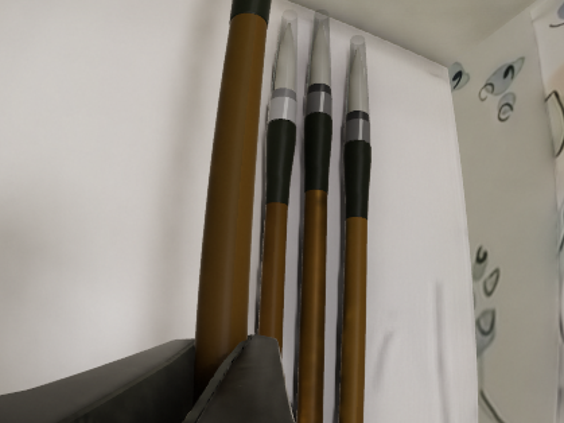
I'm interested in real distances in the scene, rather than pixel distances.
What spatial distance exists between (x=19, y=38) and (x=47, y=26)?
0.011m

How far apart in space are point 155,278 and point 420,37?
160 millimetres

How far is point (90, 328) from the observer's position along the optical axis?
0.123 m

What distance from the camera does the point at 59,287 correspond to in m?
0.122

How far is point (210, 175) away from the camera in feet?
0.246

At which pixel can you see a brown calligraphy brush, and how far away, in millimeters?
[241, 113], 77 millimeters

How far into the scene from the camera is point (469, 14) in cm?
19.0

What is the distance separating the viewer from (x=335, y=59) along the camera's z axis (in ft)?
0.636

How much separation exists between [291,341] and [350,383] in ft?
0.074

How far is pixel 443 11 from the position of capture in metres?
0.191

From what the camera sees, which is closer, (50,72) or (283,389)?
(283,389)

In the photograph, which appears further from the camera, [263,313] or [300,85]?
[300,85]

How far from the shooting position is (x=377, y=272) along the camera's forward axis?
6.69 inches

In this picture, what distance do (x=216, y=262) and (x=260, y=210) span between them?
89 millimetres

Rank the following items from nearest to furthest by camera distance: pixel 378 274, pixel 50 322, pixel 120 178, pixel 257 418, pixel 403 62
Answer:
pixel 257 418 < pixel 50 322 < pixel 120 178 < pixel 378 274 < pixel 403 62

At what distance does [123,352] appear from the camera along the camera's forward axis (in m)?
0.125

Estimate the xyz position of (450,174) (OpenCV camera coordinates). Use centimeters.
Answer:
(7.4, -1.6, 20.4)

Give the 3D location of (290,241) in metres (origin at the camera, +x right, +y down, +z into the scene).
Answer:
(0.003, 0.010, 0.158)
